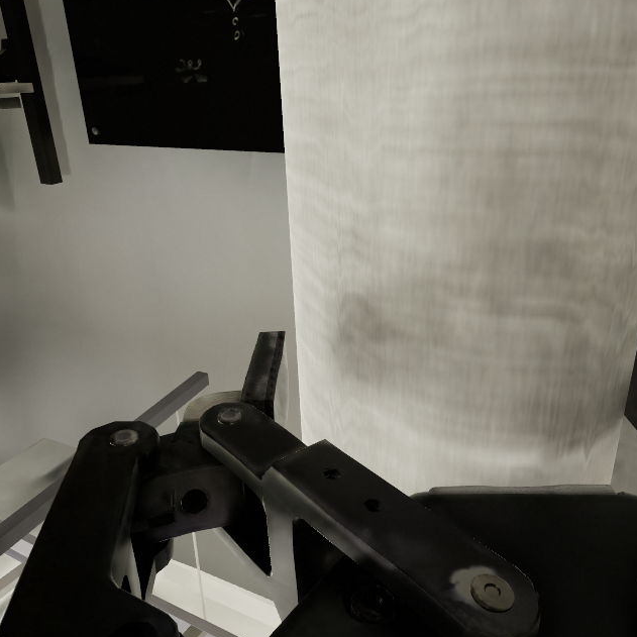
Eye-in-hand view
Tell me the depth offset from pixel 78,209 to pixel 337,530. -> approximately -179.6 cm
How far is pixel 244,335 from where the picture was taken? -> approximately 176.4 cm
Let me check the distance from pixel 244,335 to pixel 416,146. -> approximately 166.6 cm
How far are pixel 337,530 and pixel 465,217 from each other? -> approximately 6.3 cm
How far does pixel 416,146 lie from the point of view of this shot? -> approximately 11.6 cm
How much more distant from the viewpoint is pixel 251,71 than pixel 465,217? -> approximately 130.3 cm
